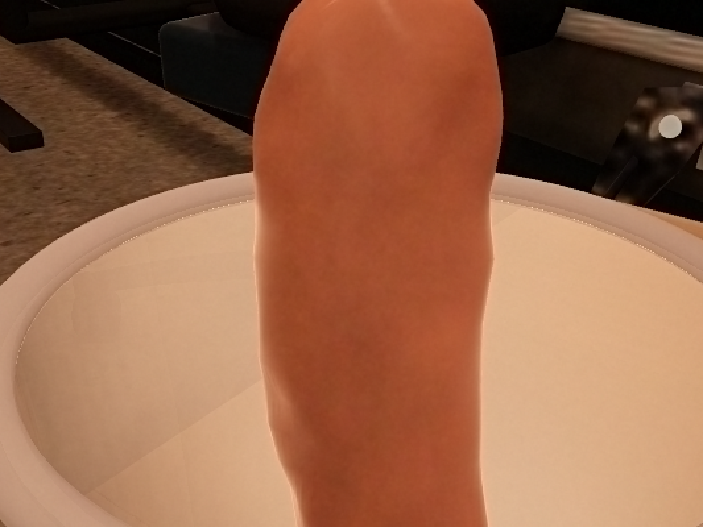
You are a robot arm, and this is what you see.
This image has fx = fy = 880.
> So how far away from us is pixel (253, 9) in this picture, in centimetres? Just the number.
82
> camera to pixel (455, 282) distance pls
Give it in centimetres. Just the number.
11
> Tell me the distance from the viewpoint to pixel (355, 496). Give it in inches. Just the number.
4
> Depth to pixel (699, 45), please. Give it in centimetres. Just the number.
88
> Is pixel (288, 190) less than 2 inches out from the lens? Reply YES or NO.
NO
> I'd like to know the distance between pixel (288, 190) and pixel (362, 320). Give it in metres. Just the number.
0.02
